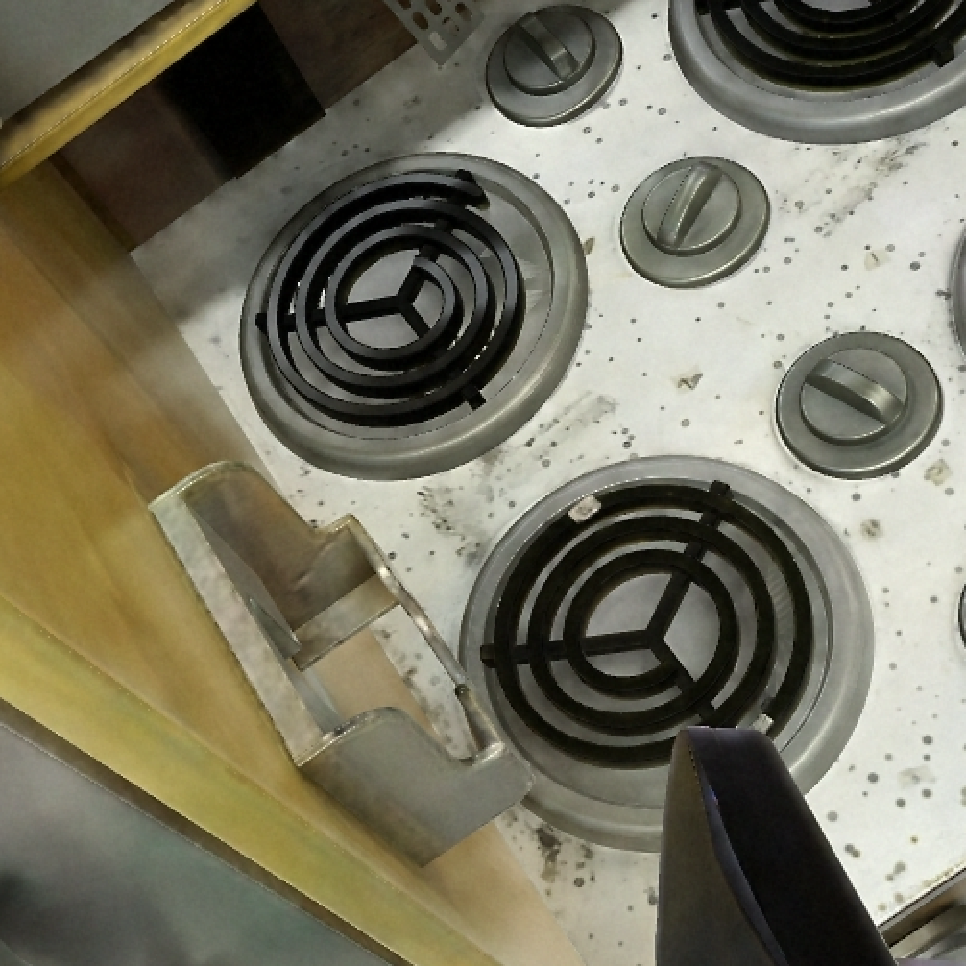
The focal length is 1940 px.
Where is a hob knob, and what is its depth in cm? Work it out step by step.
Pixel: (851, 396)
Edges: (799, 396), (910, 396)
Apparent size = 910 - 799 = 111 px
Actual size ≈ 3.5 cm
Distance from the camera = focal length · actual size / apparent size = 1940 · 3.5 / 111 = 61.2 cm
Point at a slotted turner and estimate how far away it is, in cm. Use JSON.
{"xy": [440, 56], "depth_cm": 68.9}
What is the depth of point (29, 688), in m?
0.262
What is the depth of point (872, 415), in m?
0.632
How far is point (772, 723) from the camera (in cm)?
59.8
